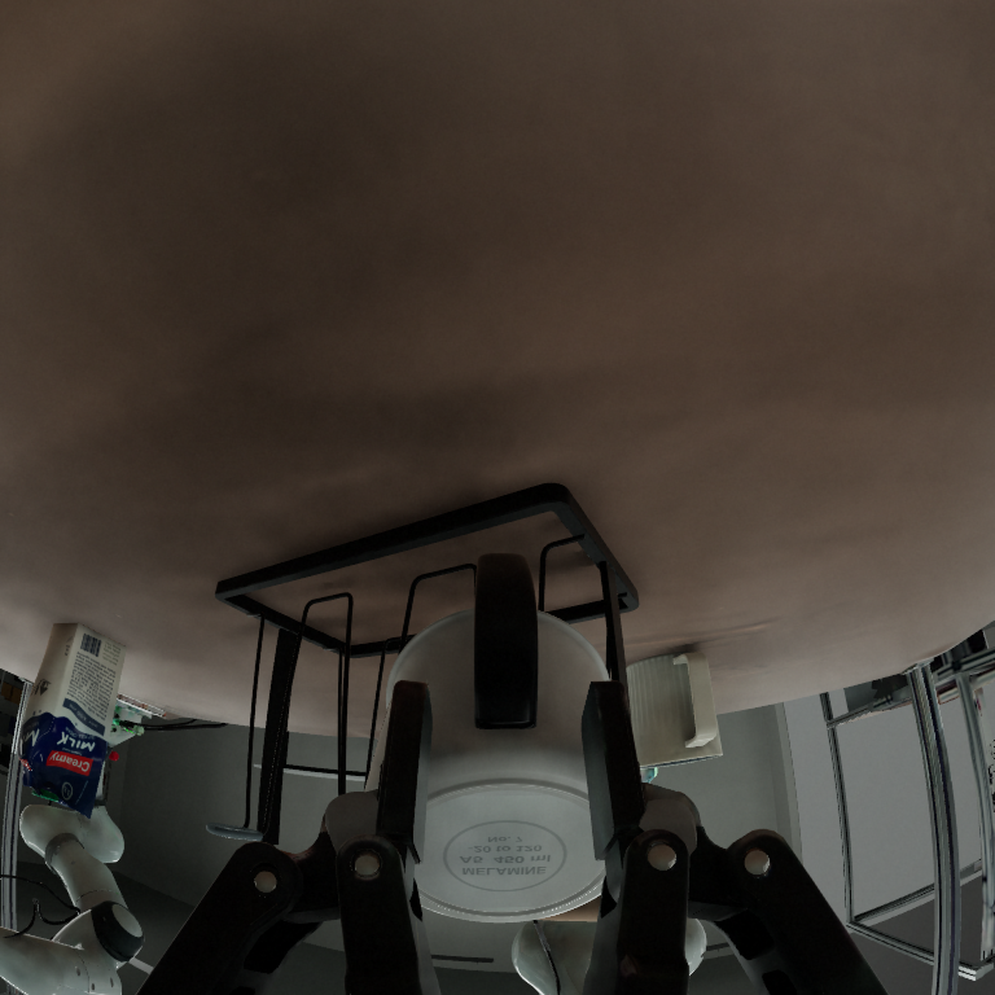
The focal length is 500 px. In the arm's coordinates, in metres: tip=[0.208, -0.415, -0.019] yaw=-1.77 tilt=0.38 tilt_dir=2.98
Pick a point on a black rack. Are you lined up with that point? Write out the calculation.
Black rack: at (478, 514)
Spot straight below the gripper: (512, 651)
Gap right in the image ≈ -0.010 m
Gap up in the image ≈ -0.050 m (as if seen from straight overhead; perspective puts the point's pixel above the landing spot)
Image right, in the arm's axes = (cos(yaw), sin(yaw)) = (cos(-1.77), sin(-1.77)) = (-0.198, -0.980)
Image up, in the arm's axes = (-sin(yaw), cos(yaw)) = (0.980, -0.198)
Move = gap right · image right + gap up · image up = -0.010 · (-0.198, -0.980) + (-0.050) · (0.980, -0.198) = (-0.047, 0.020) m
New position = tip + move = (0.208, -0.415) + (-0.047, 0.020) = (0.161, -0.395) m
Length of the move = √((-0.047)² + 0.020²) = 0.051 m
Lined up (within 0.02 m)? 0.051 ≥ 0.02, so no
